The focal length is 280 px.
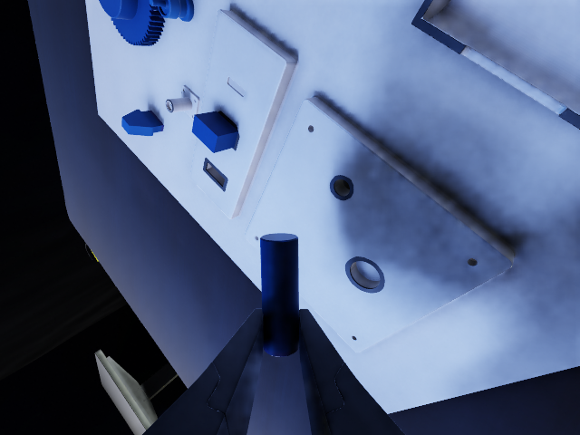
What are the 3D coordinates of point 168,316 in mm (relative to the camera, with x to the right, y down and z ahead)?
(-199, 162, 456)

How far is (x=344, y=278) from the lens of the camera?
0.159 meters

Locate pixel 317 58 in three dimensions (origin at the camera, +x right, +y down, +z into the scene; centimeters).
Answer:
(1.3, -7.3, 12.8)

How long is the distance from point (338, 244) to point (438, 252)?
4.9 centimetres

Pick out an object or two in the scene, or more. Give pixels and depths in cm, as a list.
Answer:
- blue rectangular plug [225,136]: 15.9 cm
- blue peg [277,306]: 11.2 cm
- table [129,401]: 131.5 cm

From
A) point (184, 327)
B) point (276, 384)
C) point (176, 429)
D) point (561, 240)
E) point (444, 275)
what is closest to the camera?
point (176, 429)

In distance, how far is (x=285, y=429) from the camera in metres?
0.337

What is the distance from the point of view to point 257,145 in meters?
0.161

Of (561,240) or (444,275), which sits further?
(444,275)

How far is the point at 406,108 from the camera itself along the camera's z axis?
0.113 m

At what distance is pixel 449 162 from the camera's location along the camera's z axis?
4.38 inches

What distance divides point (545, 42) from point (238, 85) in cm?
12.7

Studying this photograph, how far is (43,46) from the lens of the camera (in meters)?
0.335

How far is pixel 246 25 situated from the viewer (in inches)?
5.44

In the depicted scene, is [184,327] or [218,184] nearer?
[218,184]

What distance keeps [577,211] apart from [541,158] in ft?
0.070

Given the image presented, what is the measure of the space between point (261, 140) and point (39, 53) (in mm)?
389

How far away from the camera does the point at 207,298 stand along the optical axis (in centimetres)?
32.8
